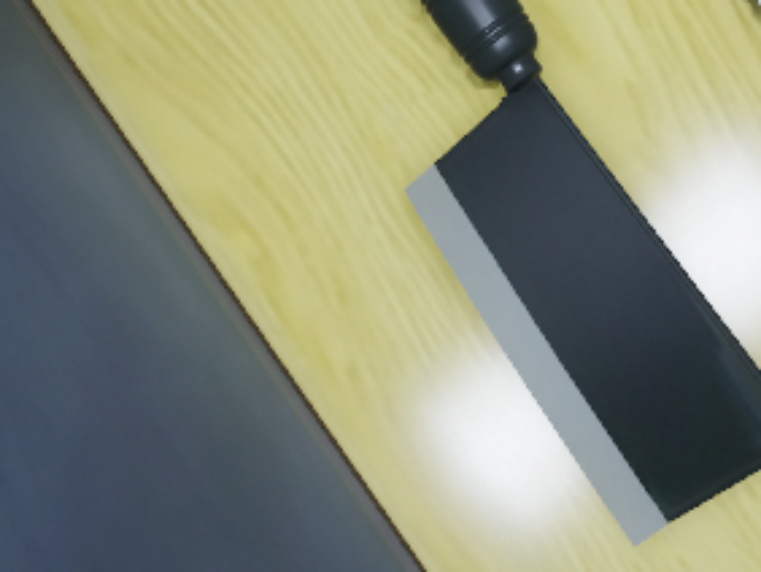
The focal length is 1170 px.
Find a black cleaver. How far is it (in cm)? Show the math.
Location: (546, 227)
Endpoints: (453, 269), (606, 167)
Size in the image = sqrt((606 - 453)^2 + (269 - 167)^2) = 184 px
Real size: about 7.5 cm
Distance from the camera = focal length * real size / size in the image = 1170 * 7.5 / 184 = 47.7 cm
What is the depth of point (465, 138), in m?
0.479
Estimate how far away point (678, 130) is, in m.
0.487
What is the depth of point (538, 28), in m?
0.492
